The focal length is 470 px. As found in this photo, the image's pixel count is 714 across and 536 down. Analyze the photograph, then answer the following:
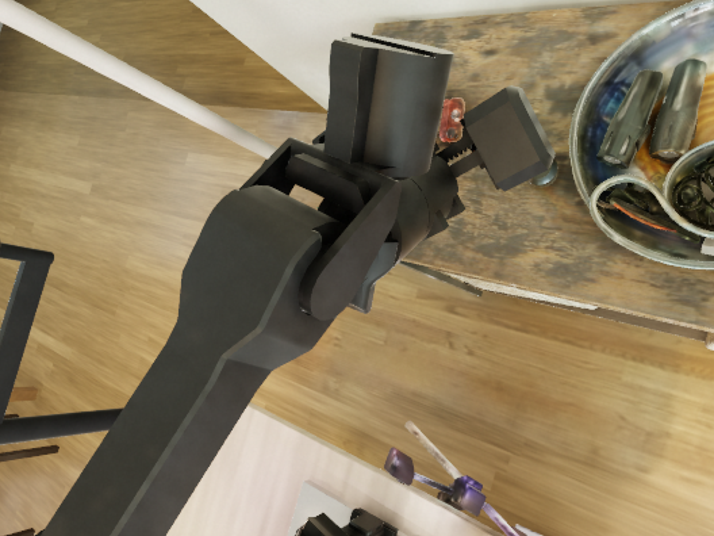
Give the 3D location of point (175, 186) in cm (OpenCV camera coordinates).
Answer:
(-80.0, -36.1, 216.3)

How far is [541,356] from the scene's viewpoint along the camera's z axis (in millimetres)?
1244

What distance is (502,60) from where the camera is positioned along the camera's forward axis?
0.63 meters

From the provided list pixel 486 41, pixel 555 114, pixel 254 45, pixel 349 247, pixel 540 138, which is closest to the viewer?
pixel 349 247

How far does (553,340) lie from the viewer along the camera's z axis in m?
1.24

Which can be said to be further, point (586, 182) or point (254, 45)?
point (254, 45)

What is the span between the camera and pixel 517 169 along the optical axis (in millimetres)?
318

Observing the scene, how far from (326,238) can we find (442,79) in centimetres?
9.8

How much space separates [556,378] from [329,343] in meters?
0.73

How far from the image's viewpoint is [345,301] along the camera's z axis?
234 millimetres

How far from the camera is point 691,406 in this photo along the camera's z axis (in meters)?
1.05

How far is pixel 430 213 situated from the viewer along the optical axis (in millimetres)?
303

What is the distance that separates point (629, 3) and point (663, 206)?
273mm

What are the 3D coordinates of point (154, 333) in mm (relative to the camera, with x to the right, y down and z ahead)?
(-856, 280, 2069)

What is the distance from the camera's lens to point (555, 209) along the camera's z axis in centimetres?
55.9

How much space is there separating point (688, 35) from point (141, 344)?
213.8 centimetres

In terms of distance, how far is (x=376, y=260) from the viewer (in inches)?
10.46

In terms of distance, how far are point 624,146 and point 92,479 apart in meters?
0.53

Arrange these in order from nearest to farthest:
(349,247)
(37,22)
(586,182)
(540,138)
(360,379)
(349,247) → (540,138) → (586,182) → (37,22) → (360,379)

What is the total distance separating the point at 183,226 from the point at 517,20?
1753 mm

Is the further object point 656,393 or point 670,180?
point 656,393

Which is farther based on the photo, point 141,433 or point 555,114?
point 555,114

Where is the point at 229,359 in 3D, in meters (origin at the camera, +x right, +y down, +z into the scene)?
(-0.057, 0.041, 0.216)
